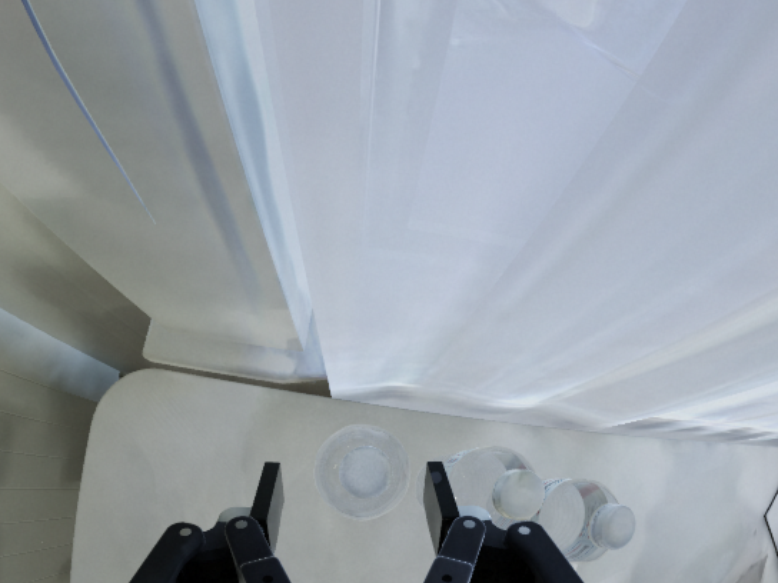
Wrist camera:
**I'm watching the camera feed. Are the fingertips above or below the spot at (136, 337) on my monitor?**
Below

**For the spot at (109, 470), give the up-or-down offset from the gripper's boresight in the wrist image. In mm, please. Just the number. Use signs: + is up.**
-140

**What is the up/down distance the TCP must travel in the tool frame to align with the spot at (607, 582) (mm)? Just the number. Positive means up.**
-254

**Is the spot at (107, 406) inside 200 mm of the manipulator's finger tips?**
No

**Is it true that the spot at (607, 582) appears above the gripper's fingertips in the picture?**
No

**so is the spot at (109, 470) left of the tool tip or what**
Yes

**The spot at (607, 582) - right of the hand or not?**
Yes

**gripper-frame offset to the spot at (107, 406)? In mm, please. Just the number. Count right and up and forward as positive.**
(-275, -80, 224)

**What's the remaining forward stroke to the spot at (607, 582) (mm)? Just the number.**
110

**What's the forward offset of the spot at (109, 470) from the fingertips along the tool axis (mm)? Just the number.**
183

